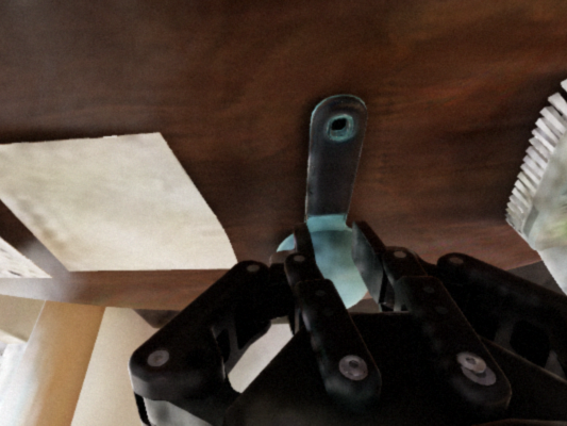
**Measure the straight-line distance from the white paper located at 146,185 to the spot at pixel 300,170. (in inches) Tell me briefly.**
Looks like 3.1 inches.

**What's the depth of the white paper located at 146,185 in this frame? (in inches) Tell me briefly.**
It's roughly 6.2 inches from the lens.

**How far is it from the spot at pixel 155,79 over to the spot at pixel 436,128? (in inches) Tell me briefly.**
That's roughly 4.6 inches.

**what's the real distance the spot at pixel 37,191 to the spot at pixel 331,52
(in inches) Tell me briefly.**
I'd say 6.0 inches.

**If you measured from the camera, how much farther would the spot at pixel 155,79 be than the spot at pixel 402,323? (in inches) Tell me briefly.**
Depth difference is 0.9 inches.

